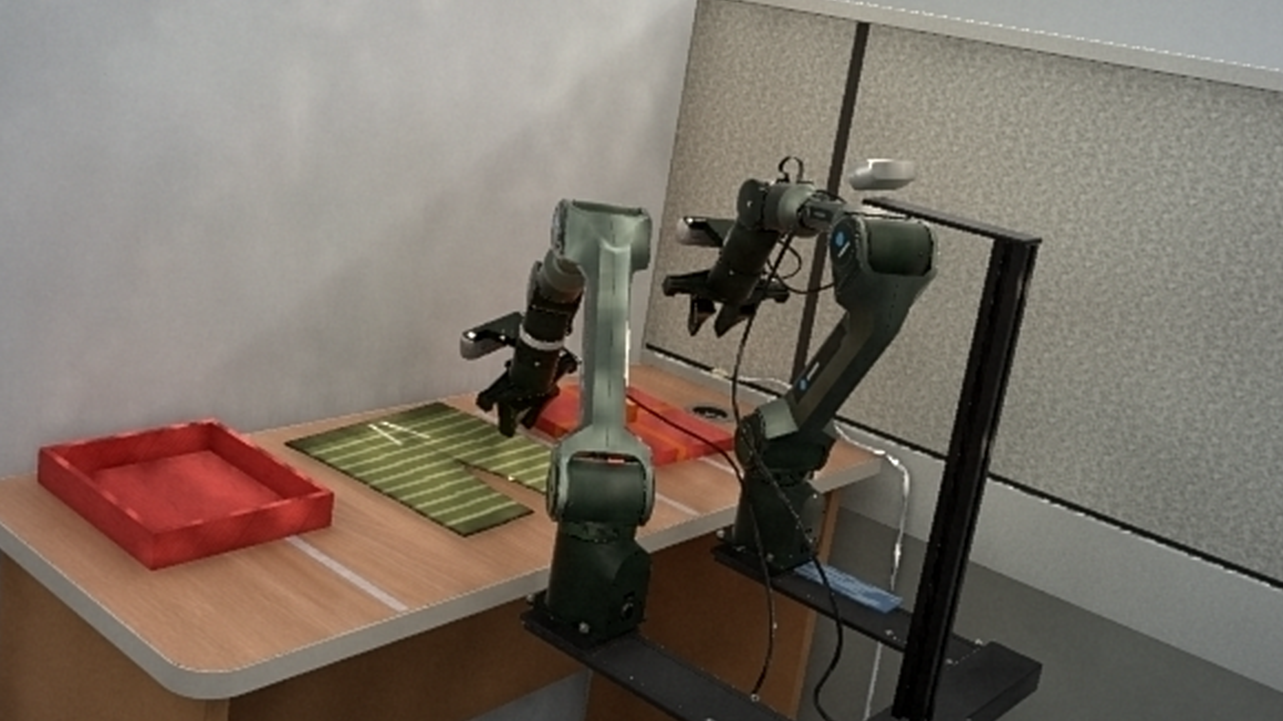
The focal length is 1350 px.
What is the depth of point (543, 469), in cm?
166.1
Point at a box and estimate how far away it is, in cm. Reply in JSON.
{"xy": [158, 474], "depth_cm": 147.7}
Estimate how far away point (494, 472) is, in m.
1.63
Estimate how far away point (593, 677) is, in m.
2.27
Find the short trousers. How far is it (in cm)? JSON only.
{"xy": [434, 476], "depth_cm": 158.9}
